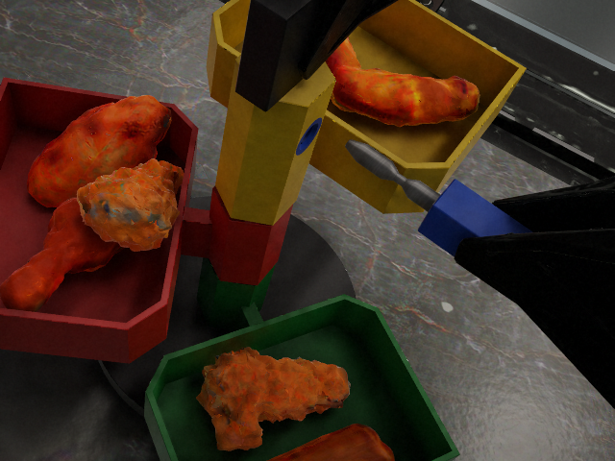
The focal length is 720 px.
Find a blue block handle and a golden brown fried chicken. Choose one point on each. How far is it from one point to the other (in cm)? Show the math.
Blue block handle: at (478, 216), depth ≈ 26.0 cm
Golden brown fried chicken: at (131, 202), depth ≈ 29.9 cm
Difference in the image plane ≈ 13.5 cm
Depth difference = 29.9 − 26.0 = 3.9 cm
Distance = √(difference in the image plane² + depth difference²) = √(13.5² + 3.9²) = 14.1 cm
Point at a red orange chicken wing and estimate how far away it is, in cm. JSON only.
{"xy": [351, 87], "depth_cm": 33.8}
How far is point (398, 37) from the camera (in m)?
0.380
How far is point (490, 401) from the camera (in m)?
0.418
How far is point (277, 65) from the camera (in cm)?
22.8
